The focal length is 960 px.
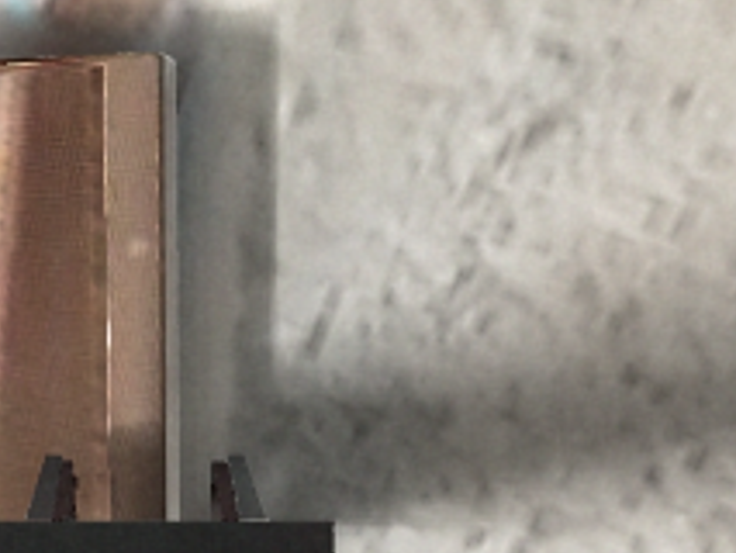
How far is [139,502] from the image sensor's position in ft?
0.61

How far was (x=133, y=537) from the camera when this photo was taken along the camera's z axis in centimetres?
7.1

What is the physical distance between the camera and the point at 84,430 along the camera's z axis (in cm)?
19.0

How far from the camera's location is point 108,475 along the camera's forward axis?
0.19 metres

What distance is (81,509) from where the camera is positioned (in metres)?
0.19

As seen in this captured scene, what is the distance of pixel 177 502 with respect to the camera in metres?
0.20

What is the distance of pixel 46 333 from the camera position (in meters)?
0.19
